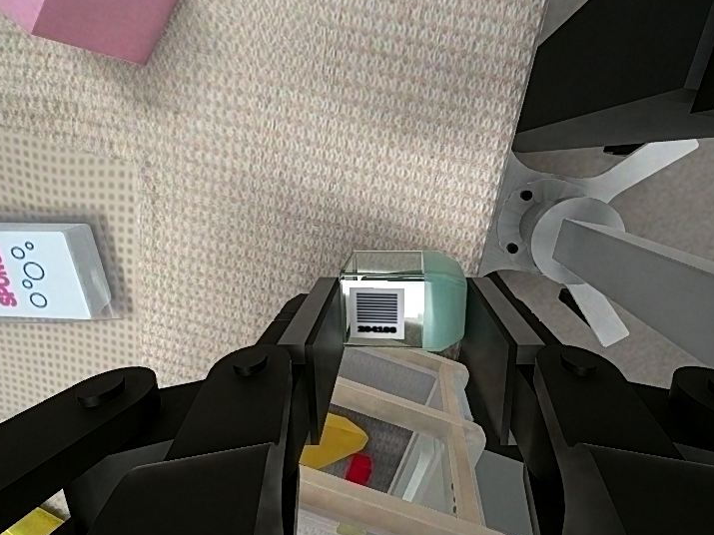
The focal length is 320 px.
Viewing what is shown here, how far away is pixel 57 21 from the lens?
17.5 cm

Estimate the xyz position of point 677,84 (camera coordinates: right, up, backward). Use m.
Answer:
(0.221, 0.127, -0.177)

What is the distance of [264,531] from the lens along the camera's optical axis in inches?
1.22

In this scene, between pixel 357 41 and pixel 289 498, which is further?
pixel 357 41

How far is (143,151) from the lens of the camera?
0.256 m

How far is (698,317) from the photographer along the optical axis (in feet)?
0.882

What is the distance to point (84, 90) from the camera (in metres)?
0.249

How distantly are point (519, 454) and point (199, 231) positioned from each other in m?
0.391

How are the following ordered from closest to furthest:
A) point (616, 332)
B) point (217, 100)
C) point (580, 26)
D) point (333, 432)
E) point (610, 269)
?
1. point (217, 100)
2. point (333, 432)
3. point (580, 26)
4. point (610, 269)
5. point (616, 332)

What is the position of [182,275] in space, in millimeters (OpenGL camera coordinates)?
(-140, -2, -287)

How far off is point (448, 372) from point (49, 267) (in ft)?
1.051

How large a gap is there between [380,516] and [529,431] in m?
0.127

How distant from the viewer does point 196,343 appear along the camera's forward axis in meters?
0.307

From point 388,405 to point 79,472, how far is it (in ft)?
0.600

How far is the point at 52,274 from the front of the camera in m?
0.281

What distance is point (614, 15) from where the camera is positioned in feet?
0.827

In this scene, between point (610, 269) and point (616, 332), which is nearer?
point (610, 269)
